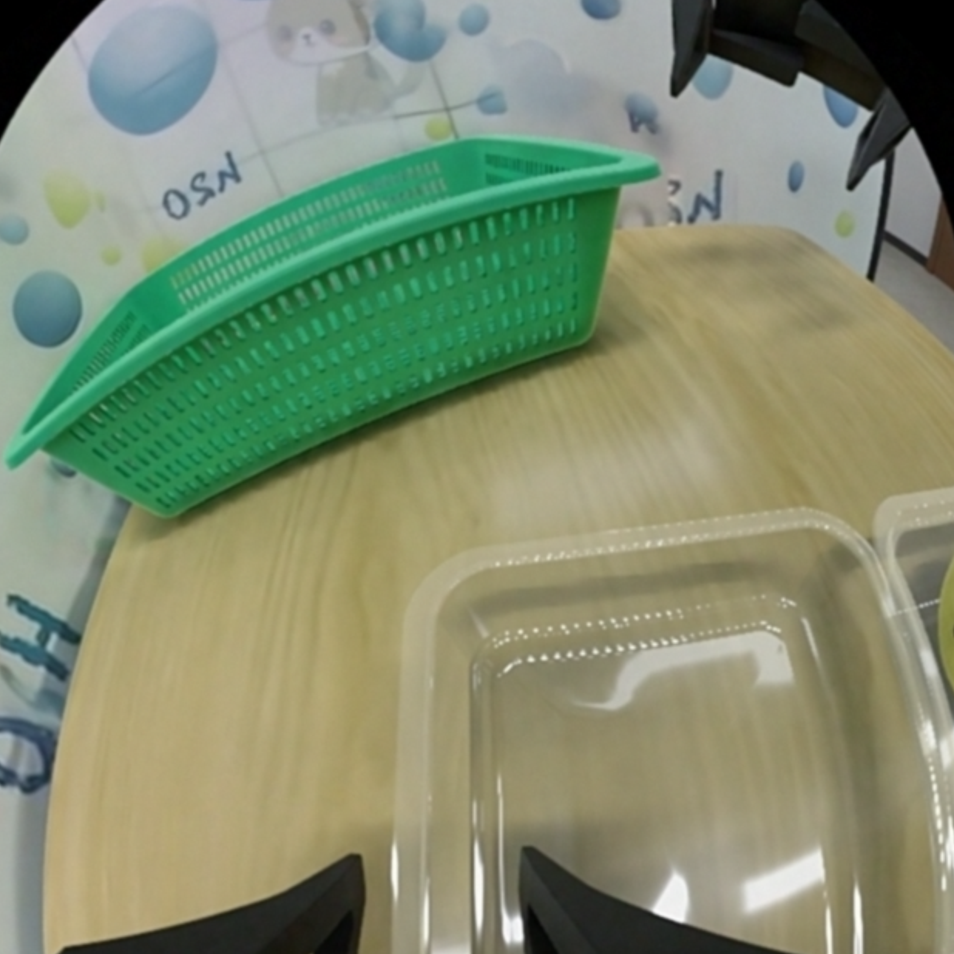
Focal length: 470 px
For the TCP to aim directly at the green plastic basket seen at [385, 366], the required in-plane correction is 3.1 centimetres left and 16.1 centimetres up.
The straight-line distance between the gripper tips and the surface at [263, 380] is 19.6 centimetres.
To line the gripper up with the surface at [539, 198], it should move 3.3 centimetres right and 20.2 centimetres up.
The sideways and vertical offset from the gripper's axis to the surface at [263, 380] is 8.3 centimetres left and 15.0 centimetres up.
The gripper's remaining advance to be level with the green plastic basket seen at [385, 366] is 11.4 centimetres.
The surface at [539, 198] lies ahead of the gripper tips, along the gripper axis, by 4.3 centimetres.
